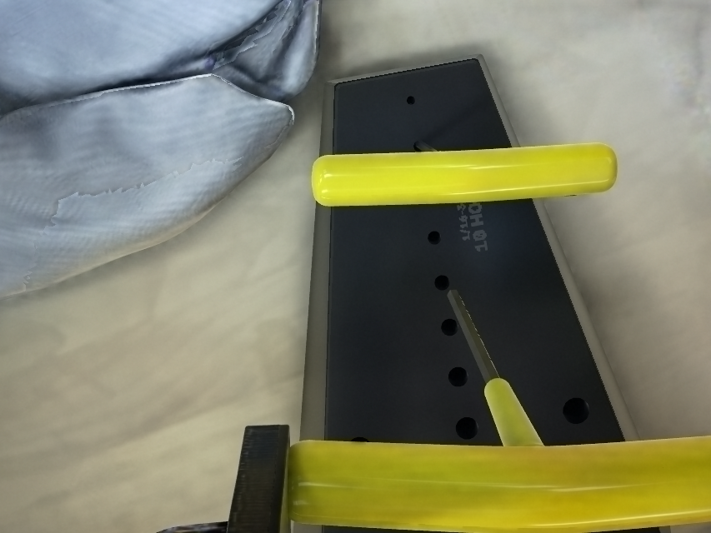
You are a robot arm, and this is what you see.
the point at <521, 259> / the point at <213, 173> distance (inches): 4.3
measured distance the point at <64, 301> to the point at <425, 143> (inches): 5.9
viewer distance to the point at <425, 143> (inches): 13.3
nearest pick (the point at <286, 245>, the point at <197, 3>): point at <197, 3>
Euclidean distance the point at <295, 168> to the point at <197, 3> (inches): 2.9
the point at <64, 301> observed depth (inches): 15.0
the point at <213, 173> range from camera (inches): 13.5
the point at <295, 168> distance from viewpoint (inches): 14.6
